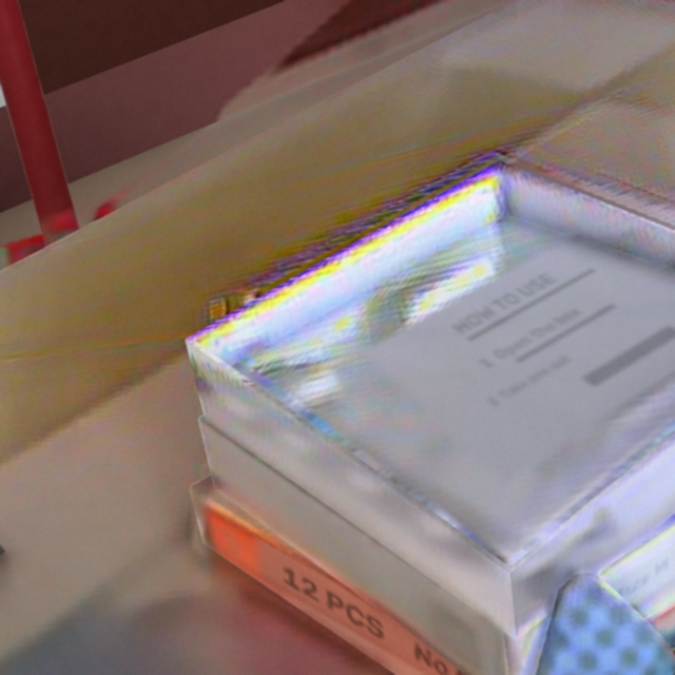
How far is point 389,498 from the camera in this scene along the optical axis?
32.8cm

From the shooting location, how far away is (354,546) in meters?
0.355

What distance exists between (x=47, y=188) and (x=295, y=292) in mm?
1160

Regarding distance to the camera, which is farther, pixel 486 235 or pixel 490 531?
pixel 486 235

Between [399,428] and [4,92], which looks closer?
[399,428]

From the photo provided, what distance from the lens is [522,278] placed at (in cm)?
41.4

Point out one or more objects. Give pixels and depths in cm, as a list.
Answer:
- white box [239,485]: 39.6 cm

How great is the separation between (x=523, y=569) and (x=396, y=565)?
0.154ft

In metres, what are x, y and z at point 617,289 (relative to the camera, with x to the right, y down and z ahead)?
(0.075, -0.013, 0.398)

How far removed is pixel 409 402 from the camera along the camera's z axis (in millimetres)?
367

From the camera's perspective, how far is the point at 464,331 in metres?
0.394

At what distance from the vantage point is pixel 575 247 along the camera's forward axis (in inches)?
16.71

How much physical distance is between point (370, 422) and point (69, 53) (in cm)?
149.2

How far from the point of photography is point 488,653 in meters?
0.324

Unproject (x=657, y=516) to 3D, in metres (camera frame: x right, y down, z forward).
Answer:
(0.072, 0.040, 0.332)

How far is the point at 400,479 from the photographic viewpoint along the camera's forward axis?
1.111ft

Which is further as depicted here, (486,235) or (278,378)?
(486,235)

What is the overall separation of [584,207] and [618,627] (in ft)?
0.471
